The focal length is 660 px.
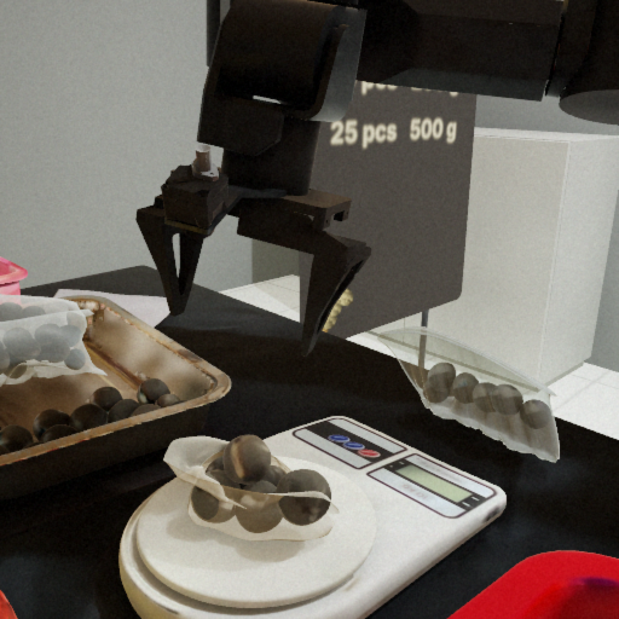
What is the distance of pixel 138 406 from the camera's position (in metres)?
0.53

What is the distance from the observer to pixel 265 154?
1.257 ft

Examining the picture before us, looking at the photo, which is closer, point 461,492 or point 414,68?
point 461,492

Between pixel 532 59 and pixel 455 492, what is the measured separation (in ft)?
1.24

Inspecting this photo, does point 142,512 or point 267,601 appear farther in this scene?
point 142,512

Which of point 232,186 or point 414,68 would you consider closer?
point 232,186

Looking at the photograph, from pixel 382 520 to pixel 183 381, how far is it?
0.25 meters

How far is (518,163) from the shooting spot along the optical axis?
7.281 ft

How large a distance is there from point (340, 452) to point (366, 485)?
0.05 m

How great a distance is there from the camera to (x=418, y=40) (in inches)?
23.32

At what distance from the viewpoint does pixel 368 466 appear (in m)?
0.47

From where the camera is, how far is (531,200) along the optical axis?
2212mm

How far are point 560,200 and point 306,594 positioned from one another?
2044 millimetres

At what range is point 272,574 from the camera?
1.133 ft

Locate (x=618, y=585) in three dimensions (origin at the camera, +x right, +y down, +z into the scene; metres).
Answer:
(0.108, 0.097, 0.230)

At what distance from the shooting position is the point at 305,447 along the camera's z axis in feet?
1.60

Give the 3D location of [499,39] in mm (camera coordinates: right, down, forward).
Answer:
(166, -236, 575)

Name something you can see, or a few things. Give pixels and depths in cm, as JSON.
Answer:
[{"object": "translucent plastic bag", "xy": [189, 455], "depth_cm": 40.1}, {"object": "filled bag", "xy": [42, 343], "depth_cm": 59.0}, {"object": "grey ball", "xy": [243, 457], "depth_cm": 37.0}]
